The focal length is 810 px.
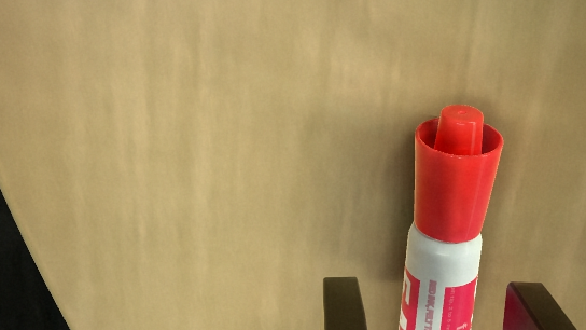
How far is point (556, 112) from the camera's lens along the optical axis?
17.9cm

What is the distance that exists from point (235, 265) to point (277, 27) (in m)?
0.062

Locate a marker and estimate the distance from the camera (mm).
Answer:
(440, 327), 186 mm

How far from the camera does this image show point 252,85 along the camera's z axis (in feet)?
0.581

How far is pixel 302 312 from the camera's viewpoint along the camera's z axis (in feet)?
0.679

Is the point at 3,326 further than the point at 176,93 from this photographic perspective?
Yes

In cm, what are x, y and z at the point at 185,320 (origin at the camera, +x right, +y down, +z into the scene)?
(-2.8, 4.0, 20.9)

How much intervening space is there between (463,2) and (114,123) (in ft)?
0.265

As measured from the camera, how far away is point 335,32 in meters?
0.171

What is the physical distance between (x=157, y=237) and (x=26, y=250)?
0.983 m

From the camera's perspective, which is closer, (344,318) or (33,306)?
(344,318)

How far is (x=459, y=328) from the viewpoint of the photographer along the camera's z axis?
0.614 ft

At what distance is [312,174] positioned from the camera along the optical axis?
7.38 inches

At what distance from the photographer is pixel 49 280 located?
0.668 ft

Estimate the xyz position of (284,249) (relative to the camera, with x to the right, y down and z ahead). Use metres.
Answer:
(-0.002, 0.021, 0.198)

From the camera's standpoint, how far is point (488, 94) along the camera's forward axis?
177mm

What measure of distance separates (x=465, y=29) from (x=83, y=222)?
100 mm

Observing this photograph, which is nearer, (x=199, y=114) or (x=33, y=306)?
(x=199, y=114)
